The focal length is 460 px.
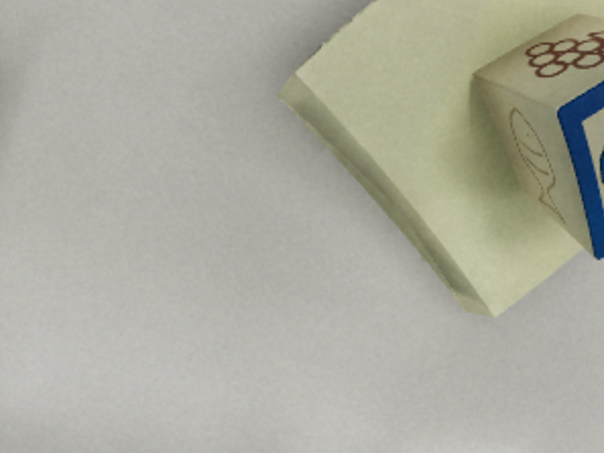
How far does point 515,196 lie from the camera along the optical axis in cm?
9.3

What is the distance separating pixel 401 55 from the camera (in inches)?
3.09

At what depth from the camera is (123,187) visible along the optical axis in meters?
0.095

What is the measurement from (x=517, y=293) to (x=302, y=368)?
2.48 inches

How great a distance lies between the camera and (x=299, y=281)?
0.112 m

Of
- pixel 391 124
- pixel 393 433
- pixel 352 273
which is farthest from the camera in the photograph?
pixel 393 433

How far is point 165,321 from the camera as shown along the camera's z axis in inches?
4.46

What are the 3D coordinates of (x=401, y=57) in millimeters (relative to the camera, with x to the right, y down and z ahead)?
(18, -31, 79)

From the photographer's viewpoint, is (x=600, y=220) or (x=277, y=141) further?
(x=277, y=141)

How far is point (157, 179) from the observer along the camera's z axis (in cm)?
9.6

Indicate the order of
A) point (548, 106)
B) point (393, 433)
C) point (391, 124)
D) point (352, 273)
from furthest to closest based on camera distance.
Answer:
point (393, 433) → point (352, 273) → point (391, 124) → point (548, 106)

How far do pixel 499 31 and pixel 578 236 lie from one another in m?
0.040

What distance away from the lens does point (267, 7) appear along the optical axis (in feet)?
0.270

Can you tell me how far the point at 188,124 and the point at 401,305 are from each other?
0.070 meters

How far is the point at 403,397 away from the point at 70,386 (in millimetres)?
106

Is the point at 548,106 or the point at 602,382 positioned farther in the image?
the point at 602,382

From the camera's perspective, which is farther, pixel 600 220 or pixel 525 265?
pixel 525 265

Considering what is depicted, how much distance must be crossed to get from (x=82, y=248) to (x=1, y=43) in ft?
0.172

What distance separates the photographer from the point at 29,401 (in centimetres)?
12.3

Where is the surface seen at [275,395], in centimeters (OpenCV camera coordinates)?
(-0.7, 5.0, 13.0)

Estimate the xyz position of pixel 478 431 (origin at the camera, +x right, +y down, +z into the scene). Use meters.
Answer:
(0.068, 0.073, 0.150)

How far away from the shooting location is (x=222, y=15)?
0.082 meters

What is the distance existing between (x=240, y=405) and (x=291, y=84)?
95mm
